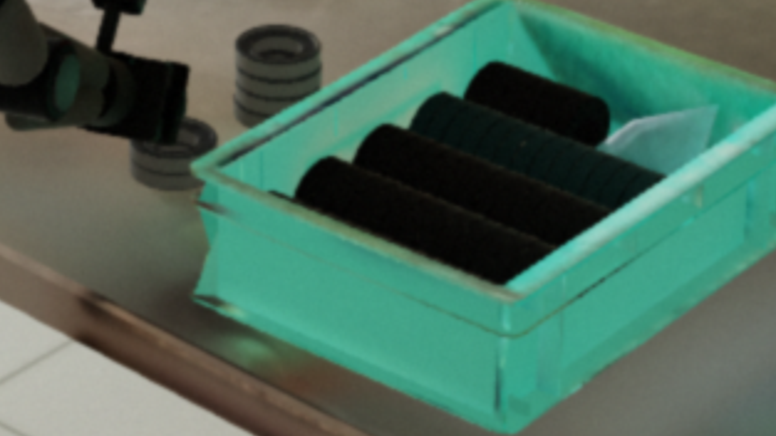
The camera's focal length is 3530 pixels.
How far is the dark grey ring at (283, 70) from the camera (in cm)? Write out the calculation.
Real span ≈ 7.1 cm
Edges: (235, 52), (319, 52)
Apparent span = 319 - 235 = 84 px
Distance = focal length × real span / apparent span = 3530 × 7.1 / 84 = 298.4 cm
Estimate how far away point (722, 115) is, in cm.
286.9
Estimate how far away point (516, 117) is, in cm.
291.7
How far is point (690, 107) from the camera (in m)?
2.888
